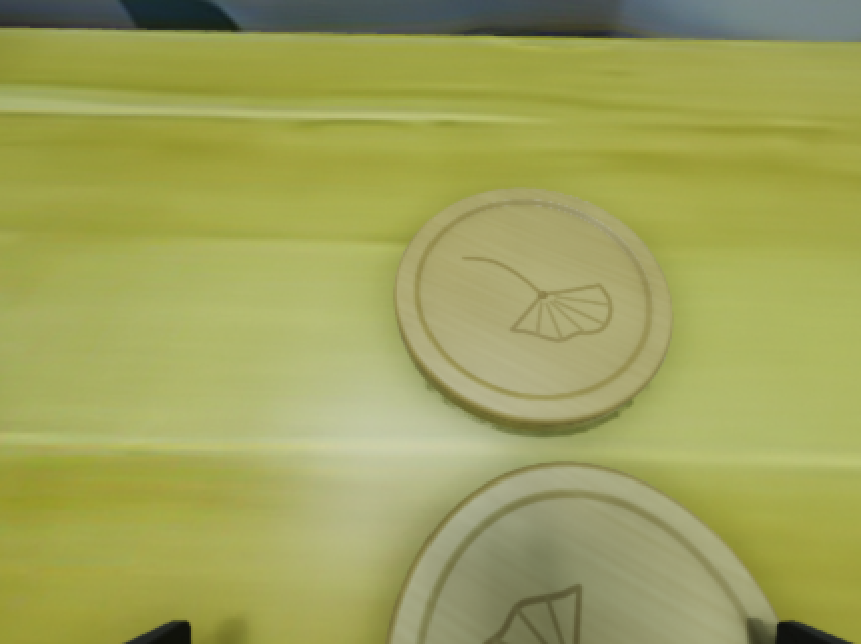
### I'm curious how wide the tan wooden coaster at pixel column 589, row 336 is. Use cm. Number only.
7.4

